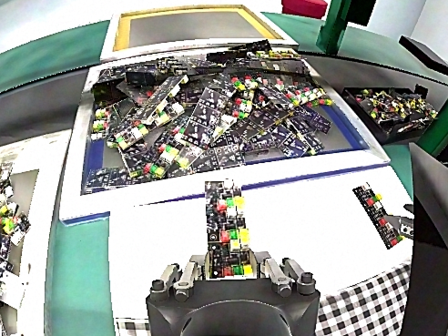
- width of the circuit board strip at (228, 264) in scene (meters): 0.04
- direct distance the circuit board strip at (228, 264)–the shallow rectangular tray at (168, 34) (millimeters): 663
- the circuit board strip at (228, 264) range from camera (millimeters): 225
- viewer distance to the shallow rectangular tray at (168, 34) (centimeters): 60
